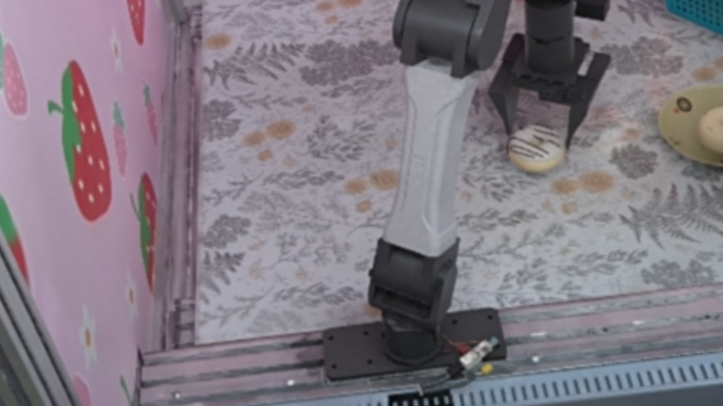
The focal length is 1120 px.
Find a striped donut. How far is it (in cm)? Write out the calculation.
Pixel: (530, 142)
Opposite edges: (507, 147), (564, 147)
Size in the image = 564 - 507 = 57 px
True size: about 7.0 cm
Depth = focal length * true size / size in the image = 1120 * 7.0 / 57 = 137.5 cm
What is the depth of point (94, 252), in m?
1.166
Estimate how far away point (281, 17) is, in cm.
174.7
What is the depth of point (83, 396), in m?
1.062
